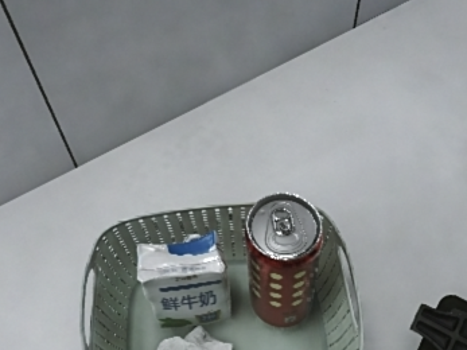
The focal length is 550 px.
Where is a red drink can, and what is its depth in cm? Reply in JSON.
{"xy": [288, 252], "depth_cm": 38.7}
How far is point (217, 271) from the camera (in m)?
0.429
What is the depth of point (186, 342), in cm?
47.8
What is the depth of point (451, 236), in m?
0.534
